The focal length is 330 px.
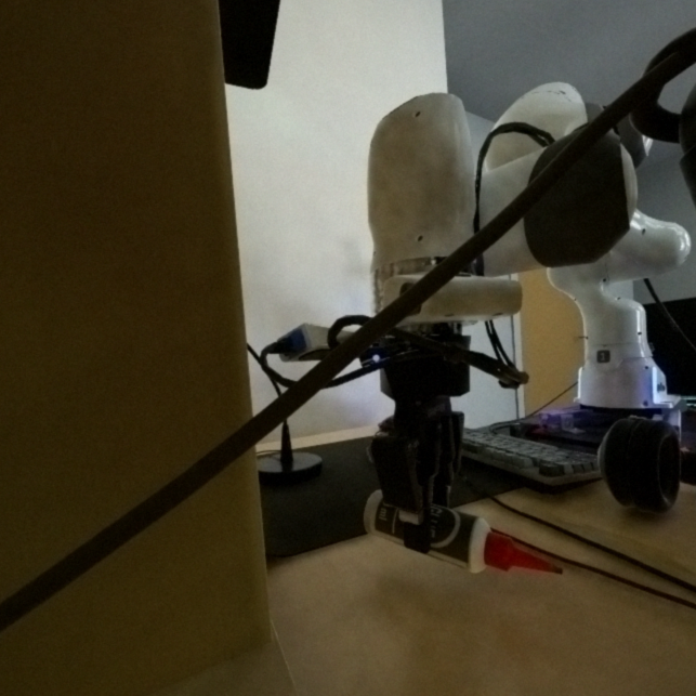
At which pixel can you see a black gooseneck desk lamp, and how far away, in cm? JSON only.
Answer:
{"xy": [310, 468], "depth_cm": 51.9}

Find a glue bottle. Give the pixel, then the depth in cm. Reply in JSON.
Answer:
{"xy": [463, 552], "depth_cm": 24.2}

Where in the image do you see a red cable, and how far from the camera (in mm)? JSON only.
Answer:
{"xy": [645, 589], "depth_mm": 230}

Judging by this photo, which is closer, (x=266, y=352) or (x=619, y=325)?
(x=266, y=352)

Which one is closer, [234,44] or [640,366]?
[234,44]

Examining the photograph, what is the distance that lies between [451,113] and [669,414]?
82.5cm

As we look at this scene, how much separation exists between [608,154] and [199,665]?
1.355 feet

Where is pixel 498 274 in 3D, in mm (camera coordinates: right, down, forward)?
(143, -68, 323)

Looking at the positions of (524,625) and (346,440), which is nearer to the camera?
(524,625)

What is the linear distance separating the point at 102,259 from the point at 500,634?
329 mm

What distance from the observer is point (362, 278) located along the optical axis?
1.347 metres

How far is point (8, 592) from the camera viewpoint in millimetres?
147

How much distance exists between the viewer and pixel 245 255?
1153 millimetres

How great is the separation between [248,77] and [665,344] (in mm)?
1342

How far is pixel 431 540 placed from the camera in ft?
0.845

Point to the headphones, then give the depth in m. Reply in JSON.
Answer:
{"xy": [626, 468], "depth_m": 0.339}

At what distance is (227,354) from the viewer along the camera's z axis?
19.7 cm

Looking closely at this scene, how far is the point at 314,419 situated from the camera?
1215mm

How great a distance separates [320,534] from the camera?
0.348 metres

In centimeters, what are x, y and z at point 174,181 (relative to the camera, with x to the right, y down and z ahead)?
(-9.7, -9.2, 19.2)

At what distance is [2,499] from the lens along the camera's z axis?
15.0cm
